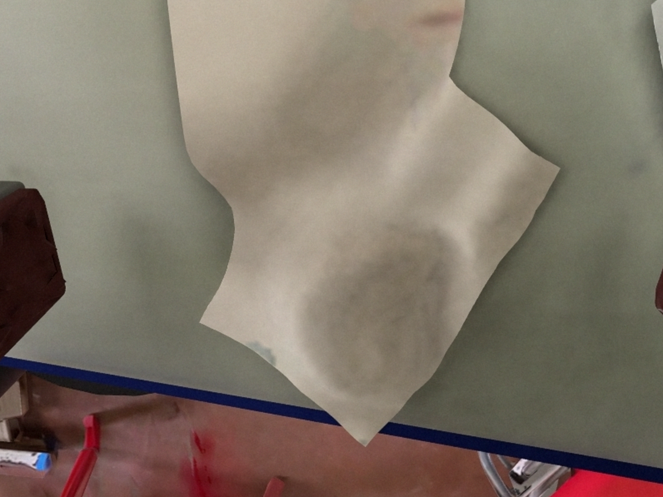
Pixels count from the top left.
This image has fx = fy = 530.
what is the distance from camera to the spot at pixel 498,416 minus the distance to the cream fabric offcut seen at 371,142
Answer in cm. Format: JSON
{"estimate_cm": 2.9}
Calculate the distance from the cream fabric offcut seen at 371,142 to the spot at pixel 498,416. Answer in cm. Format: JSON
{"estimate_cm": 7.5}
I'm checking: the spot at pixel 10,368 further than 76 cm from the camera? Format: JSON
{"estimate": false}
How much distance separates the camera from the spot at pixel 222,59 (cm)? Format: JSON
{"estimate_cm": 8.6}
Say which is nearer to the lens: the spot at pixel 486,261 or the spot at pixel 629,482. Format: JSON
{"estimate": "spot at pixel 486,261"}
